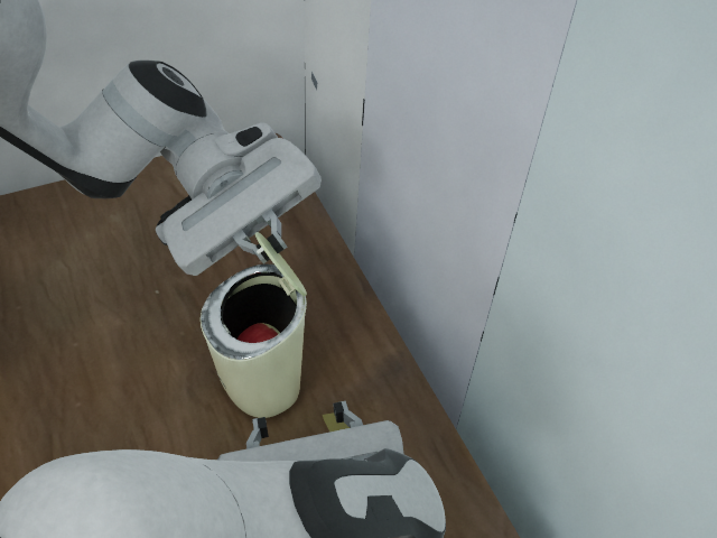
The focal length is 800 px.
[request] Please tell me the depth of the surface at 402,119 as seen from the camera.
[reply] 42.1 in
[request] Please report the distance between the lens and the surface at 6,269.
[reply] 46.5 in
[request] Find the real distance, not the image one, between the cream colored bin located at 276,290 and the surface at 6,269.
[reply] 17.8 in
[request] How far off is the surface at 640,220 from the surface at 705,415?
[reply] 6.9 in
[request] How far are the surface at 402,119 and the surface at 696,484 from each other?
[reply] 23.0 in
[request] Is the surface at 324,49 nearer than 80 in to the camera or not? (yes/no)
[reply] yes
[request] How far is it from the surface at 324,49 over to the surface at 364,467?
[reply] 33.3 in
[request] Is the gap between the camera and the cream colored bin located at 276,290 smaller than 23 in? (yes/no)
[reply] no
